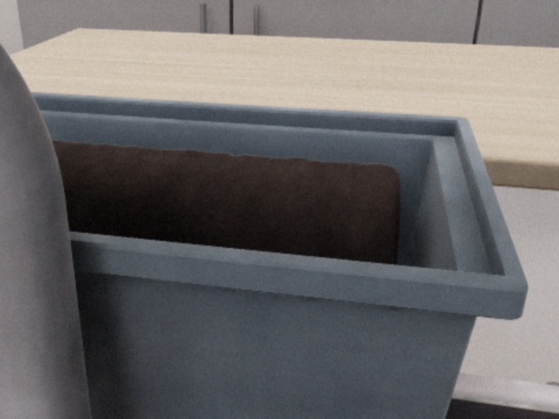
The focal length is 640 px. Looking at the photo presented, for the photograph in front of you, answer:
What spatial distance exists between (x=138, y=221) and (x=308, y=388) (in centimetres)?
7.0

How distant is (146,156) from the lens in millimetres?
199

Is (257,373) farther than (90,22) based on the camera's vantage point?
No

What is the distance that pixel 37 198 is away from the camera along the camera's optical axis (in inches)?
4.22

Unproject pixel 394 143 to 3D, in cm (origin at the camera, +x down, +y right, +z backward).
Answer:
(-2.1, 3.7, -20.8)

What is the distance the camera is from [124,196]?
0.182 m

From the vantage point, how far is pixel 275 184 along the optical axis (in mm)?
181

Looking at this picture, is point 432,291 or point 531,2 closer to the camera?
point 432,291

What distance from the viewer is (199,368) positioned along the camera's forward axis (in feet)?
0.481

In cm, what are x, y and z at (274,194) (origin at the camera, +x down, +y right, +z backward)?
(-0.4, -0.1, -17.8)

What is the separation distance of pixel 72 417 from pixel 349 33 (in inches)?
43.21

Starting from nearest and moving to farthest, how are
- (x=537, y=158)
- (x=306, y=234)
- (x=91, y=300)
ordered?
1. (x=91, y=300)
2. (x=306, y=234)
3. (x=537, y=158)

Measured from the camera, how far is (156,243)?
0.129 m

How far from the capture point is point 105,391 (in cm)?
15.6

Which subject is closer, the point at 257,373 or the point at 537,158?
the point at 257,373

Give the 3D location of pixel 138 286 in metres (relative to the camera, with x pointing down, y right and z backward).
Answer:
(0.017, -0.031, -0.136)

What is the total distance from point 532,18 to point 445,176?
3.417 feet

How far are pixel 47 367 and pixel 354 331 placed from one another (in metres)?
0.061

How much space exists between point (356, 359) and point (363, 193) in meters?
0.055

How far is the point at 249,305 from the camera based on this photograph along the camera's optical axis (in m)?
0.134

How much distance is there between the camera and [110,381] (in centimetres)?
15.4

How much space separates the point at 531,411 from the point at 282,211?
0.092 metres

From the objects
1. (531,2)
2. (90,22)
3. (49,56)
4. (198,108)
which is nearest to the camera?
(198,108)
